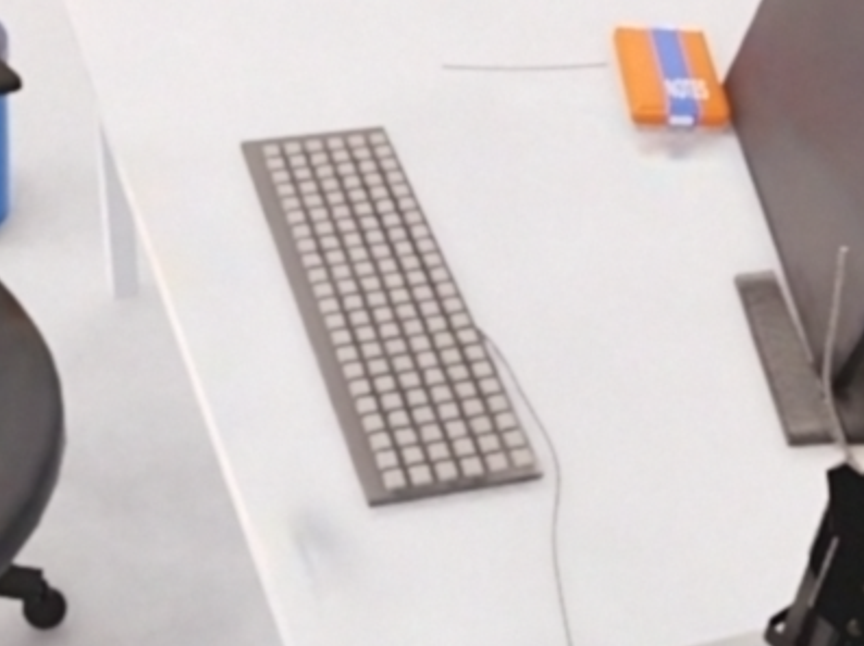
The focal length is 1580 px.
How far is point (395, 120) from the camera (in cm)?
146.1
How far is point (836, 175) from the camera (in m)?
1.268
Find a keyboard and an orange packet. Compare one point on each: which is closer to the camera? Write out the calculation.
Keyboard: at (416, 423), depth ≈ 117.4 cm
Orange packet: at (680, 72), depth ≈ 151.0 cm
Comparison: 117.4 < 151.0
Answer: keyboard
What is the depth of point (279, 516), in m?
1.116
